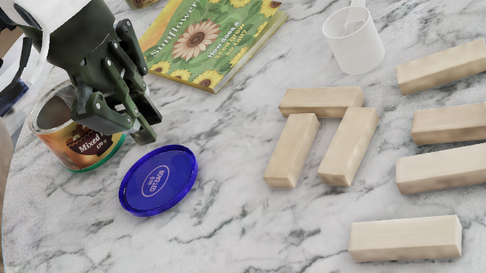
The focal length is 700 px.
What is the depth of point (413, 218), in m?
0.520
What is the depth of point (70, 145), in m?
0.741
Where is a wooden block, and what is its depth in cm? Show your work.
Position in the image: (445, 175)
Opposite edges: (438, 151), (445, 188)
Apparent size = √((445 − 438)² + (188 − 151)²) = 38 px
Physical size ≈ 2.9 cm
Distance = focal length × physical size / apparent size = 700 × 2.9 / 38 = 53.4 cm
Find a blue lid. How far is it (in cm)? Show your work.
Position in the image: (150, 180)
Opposite edges: (127, 212), (190, 149)
Apparent size = √((190 − 127)² + (212 − 149)²) = 89 px
Physical size ≈ 8.7 cm
Distance = focal length × physical size / apparent size = 700 × 8.7 / 89 = 68.4 cm
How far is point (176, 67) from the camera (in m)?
0.810
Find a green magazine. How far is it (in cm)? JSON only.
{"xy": [218, 36], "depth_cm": 80.6}
